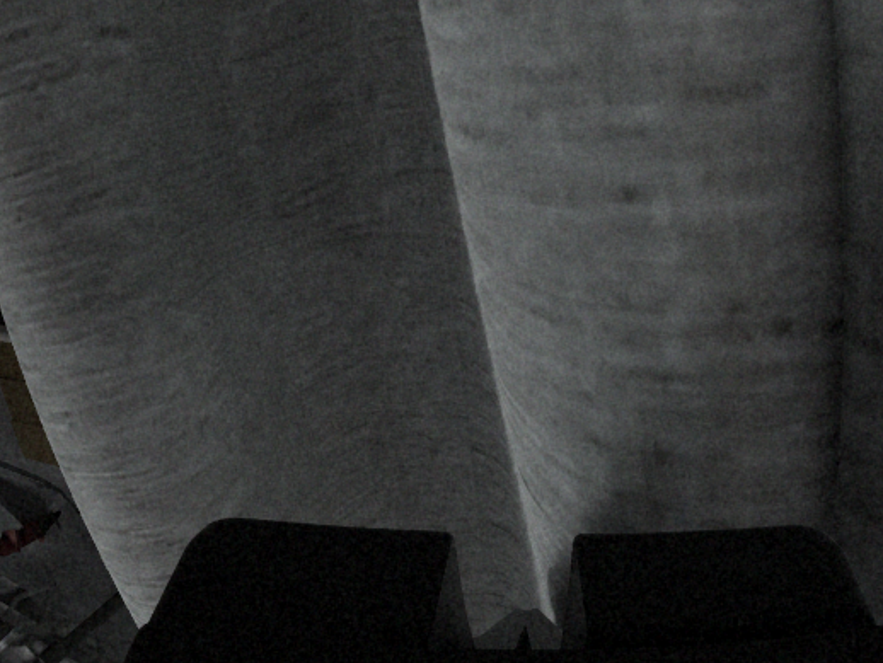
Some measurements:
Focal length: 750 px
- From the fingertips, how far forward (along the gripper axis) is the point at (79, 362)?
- around 0.025 metres
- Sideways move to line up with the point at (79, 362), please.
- left by 0.107 metres
